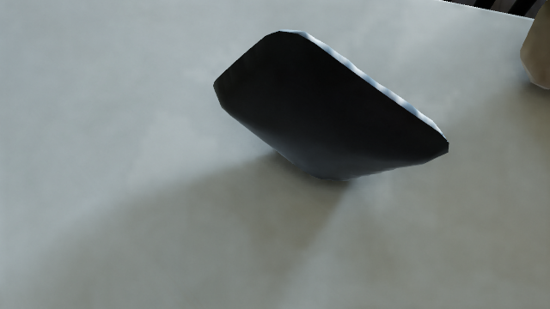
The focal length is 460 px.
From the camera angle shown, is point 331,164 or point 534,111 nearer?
point 331,164

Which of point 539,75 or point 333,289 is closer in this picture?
point 333,289

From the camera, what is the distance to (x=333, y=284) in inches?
10.48

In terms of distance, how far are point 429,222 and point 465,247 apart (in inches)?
0.97

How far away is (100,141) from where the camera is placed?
0.975 ft

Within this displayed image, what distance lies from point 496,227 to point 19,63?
1.079 feet

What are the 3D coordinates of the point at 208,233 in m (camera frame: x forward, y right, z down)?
(0.276, -0.040, 0.047)

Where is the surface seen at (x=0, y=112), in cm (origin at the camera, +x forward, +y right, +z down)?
(30.4, -18.0, -2.8)

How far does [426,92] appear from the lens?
313mm

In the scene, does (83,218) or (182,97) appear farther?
(182,97)

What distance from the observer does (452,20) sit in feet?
1.097

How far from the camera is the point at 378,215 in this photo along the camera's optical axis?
11.07 inches

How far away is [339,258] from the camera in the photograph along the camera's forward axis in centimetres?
27.1

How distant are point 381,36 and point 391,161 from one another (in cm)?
13.6

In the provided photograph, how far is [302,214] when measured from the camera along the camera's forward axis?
28.1 cm

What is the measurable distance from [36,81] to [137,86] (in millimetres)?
69

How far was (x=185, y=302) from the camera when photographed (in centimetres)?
26.2
